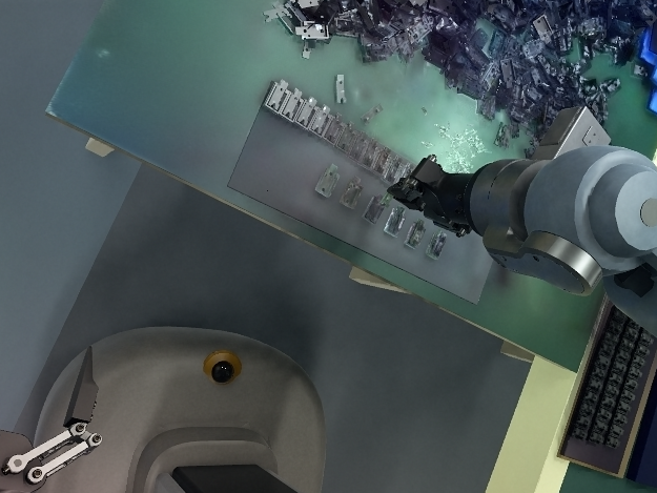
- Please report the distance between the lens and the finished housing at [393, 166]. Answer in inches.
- 29.2 inches.
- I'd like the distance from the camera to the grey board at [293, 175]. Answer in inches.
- 27.2 inches.
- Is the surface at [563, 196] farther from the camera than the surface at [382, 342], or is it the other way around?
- The surface at [382, 342].
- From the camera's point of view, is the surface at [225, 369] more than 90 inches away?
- No.
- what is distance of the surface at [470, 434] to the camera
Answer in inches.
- 68.7 inches.
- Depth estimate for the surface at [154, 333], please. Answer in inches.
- 45.6 inches.
